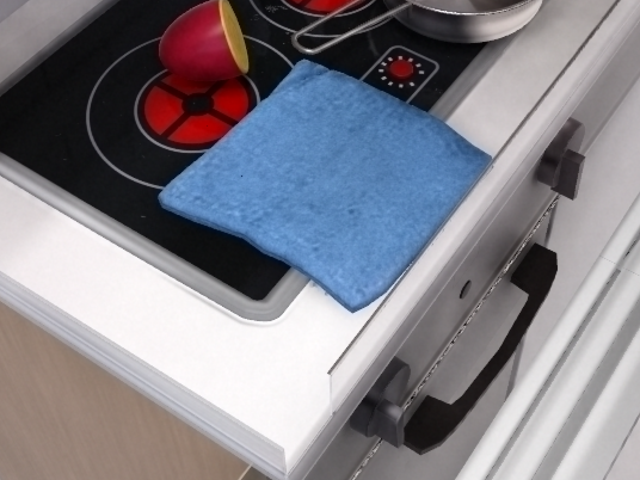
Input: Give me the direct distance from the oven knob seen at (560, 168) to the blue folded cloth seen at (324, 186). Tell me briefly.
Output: I'd say 7.4 in.
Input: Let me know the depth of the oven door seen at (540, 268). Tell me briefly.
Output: Around 27.3 in.
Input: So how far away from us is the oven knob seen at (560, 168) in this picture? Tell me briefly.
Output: It's roughly 24.6 in from the lens.
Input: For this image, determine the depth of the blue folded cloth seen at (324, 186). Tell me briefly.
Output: About 19.6 in.
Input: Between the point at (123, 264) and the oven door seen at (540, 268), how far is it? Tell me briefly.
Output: Around 12.1 in.
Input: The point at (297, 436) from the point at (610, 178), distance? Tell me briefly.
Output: 19.9 in
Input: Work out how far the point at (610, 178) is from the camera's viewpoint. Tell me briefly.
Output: Roughly 33.9 in from the viewpoint.
